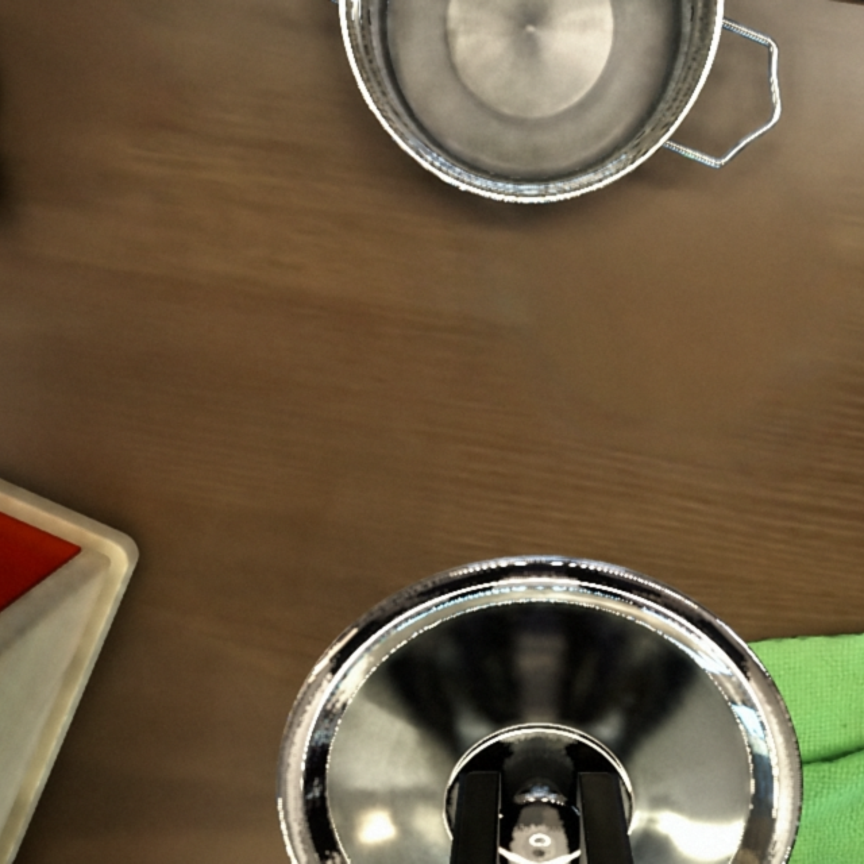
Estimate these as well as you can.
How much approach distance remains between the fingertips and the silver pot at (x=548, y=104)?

Approx. 13.0 cm.

